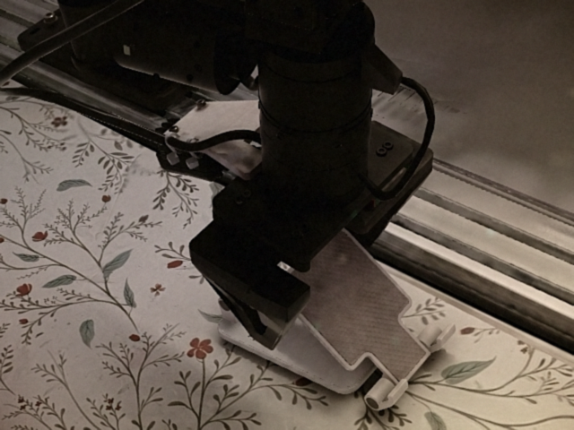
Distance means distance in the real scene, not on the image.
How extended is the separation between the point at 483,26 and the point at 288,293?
1.450ft

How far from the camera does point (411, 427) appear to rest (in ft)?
2.354

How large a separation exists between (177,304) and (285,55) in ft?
0.982

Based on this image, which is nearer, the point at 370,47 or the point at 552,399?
the point at 370,47

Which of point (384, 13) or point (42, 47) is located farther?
point (384, 13)

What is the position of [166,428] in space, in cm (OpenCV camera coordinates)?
(-7.3, 12.9, 75.4)

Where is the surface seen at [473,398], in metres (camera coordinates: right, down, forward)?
(0.108, 0.106, 0.725)

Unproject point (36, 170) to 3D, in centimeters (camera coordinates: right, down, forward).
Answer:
(-19.8, -3.5, 98.6)

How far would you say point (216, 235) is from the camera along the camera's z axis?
66.6 cm

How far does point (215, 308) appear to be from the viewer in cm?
82.5

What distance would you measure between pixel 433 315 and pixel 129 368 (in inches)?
7.72

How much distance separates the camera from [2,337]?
2.772 feet

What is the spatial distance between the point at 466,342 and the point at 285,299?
166 millimetres

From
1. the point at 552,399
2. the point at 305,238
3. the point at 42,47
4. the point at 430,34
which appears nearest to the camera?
the point at 42,47

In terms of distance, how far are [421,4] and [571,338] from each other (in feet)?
1.256

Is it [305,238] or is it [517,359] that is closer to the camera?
[305,238]

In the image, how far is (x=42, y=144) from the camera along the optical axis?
101.2 cm

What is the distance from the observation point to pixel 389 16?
3.432 feet

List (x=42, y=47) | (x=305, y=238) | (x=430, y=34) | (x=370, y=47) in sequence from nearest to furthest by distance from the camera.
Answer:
(x=42, y=47) → (x=370, y=47) → (x=305, y=238) → (x=430, y=34)

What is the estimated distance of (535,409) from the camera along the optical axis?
0.710 metres

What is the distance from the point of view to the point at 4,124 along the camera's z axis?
104.7 centimetres

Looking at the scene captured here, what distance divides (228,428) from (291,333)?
0.076m

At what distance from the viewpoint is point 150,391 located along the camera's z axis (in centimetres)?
78.0
